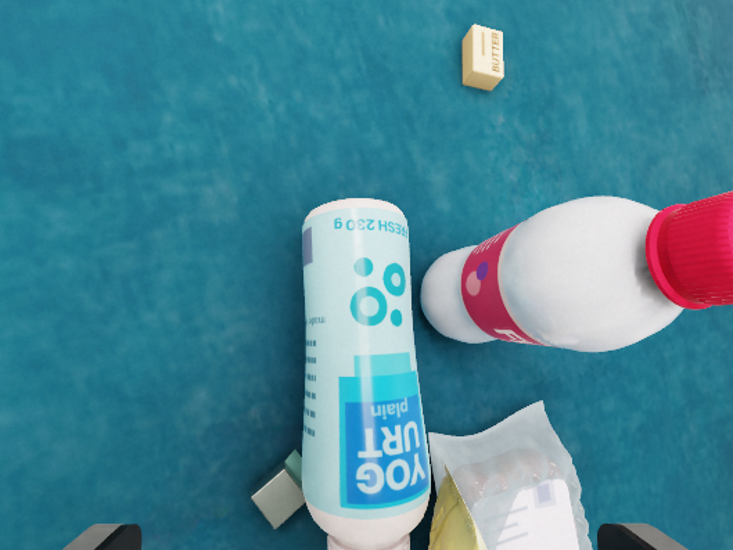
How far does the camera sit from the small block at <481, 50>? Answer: about 10.2in
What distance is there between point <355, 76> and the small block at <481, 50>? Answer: about 3.9in
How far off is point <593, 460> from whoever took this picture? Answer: about 9.8in
